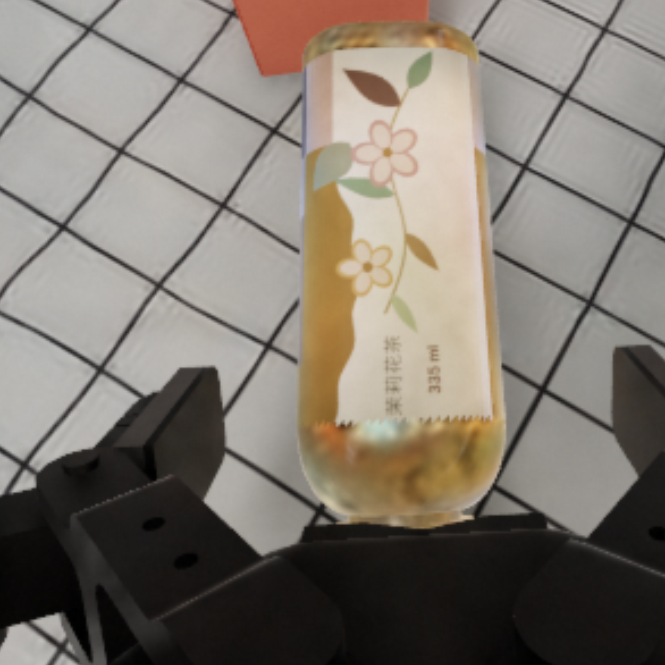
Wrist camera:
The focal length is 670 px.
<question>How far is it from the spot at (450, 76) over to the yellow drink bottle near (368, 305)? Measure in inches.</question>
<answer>3.1 inches</answer>
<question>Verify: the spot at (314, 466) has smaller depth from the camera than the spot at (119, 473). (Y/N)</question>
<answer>N</answer>
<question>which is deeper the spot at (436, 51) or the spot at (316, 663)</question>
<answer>The spot at (436, 51)</answer>
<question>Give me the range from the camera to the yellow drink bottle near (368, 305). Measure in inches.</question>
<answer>7.5 inches</answer>
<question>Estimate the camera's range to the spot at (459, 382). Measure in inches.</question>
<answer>7.3 inches</answer>
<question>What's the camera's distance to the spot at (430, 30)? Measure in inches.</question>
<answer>8.1 inches</answer>
